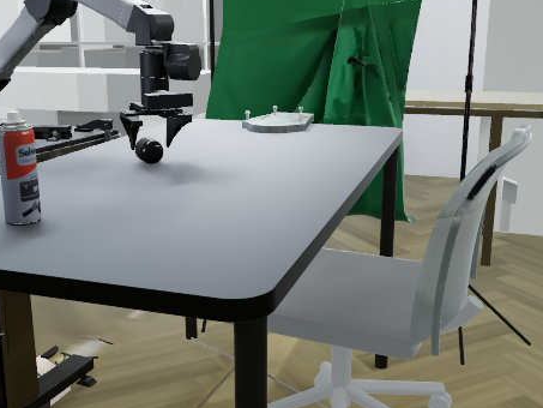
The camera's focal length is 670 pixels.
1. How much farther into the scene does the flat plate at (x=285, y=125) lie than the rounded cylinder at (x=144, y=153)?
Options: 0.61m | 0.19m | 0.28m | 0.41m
0.41m
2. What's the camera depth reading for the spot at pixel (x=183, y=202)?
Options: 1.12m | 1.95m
1.12m
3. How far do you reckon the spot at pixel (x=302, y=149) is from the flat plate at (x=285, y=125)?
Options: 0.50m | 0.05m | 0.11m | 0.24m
0.24m
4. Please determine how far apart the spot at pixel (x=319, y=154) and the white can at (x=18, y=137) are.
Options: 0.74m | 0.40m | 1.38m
0.74m
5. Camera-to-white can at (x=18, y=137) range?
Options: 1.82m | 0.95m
0.95m
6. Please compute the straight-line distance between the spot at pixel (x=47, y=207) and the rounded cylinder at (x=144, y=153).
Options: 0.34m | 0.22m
0.34m
